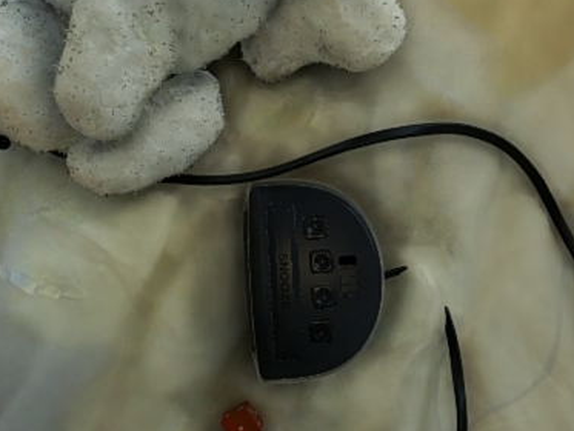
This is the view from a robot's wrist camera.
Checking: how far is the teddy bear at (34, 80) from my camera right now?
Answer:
15.5 centimeters.
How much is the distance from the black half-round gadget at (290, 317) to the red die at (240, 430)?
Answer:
7.2 centimeters.
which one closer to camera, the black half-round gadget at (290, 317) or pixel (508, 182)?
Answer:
The black half-round gadget at (290, 317).
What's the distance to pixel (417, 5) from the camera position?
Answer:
20.6 centimeters.
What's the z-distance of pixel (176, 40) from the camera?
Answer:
16.5 centimeters.
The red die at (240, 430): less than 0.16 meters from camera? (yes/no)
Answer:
No.
